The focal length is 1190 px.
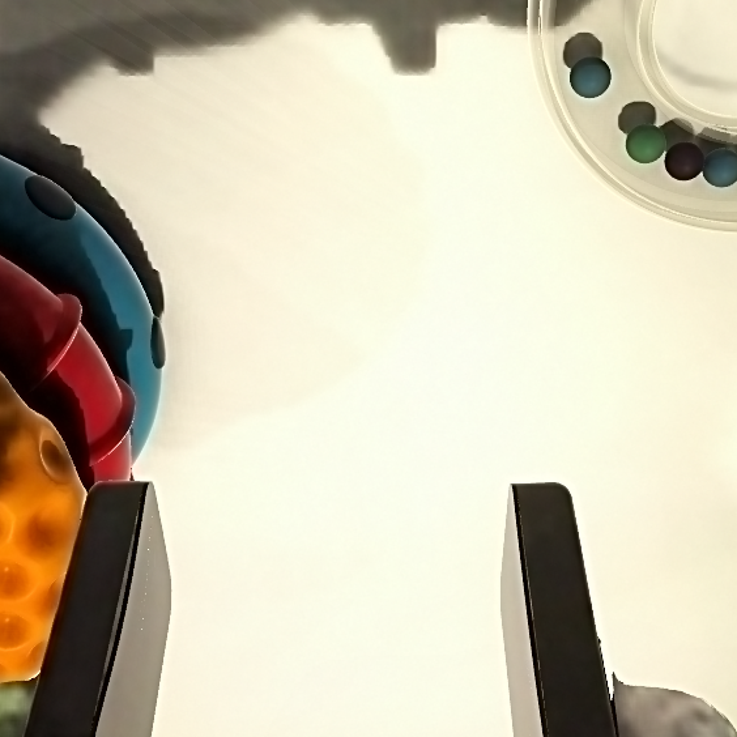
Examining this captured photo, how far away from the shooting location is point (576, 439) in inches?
10.66

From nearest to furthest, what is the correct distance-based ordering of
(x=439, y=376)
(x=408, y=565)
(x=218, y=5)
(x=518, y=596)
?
1. (x=518, y=596)
2. (x=218, y=5)
3. (x=439, y=376)
4. (x=408, y=565)

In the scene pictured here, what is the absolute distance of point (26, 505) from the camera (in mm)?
177

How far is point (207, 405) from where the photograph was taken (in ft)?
0.862

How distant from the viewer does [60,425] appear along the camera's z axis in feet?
0.647

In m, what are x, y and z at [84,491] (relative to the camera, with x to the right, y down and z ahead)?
(-0.045, 0.020, 0.190)

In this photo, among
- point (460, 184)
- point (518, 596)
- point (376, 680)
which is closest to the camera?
point (518, 596)

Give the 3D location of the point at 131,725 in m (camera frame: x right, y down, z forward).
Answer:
(-0.024, 0.037, 0.124)

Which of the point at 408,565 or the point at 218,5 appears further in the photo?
the point at 408,565

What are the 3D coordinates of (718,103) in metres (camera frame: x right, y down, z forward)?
(0.065, -0.049, 0.221)

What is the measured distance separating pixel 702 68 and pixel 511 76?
0.115 feet

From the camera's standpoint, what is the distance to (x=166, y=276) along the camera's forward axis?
242mm

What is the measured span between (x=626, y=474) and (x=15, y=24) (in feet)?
0.538

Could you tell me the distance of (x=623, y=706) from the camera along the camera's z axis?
0.379 feet

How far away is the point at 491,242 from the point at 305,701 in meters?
0.150

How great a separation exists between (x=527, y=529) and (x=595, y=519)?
162 millimetres

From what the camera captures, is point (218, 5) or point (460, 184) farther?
point (460, 184)

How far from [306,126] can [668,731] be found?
0.460ft

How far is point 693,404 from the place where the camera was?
0.265 meters

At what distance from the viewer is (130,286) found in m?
0.223

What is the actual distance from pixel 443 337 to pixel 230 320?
4.5cm

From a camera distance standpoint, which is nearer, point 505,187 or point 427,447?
point 505,187

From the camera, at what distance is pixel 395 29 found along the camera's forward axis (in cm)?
21.1
